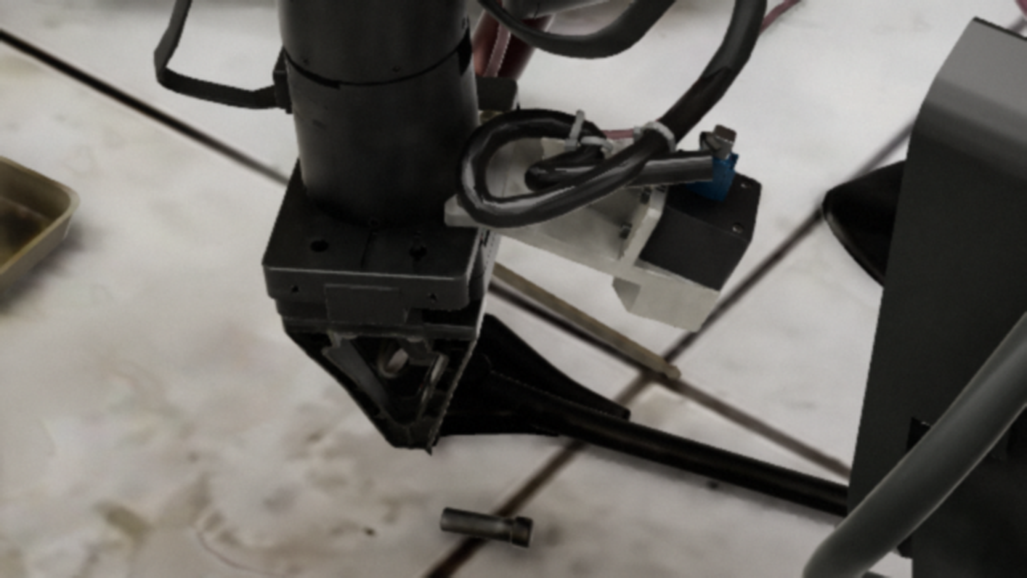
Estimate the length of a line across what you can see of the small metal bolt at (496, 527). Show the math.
Physical size ~ 3.2 cm
Edge pixels: (441, 516), (532, 534)
Size in the image = sqrt((532 - 441)**2 + (534 - 516)**2) = 93 px
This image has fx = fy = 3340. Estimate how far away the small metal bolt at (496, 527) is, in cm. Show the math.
Distance from the camera = focal length * physical size / size in the image = 3340 * 3.2 / 93 = 114.9 cm
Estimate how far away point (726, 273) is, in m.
1.03
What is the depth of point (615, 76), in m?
1.34
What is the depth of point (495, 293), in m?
1.25
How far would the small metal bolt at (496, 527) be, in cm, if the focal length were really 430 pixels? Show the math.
Distance from the camera = focal length * physical size / size in the image = 430 * 3.2 / 93 = 14.8 cm
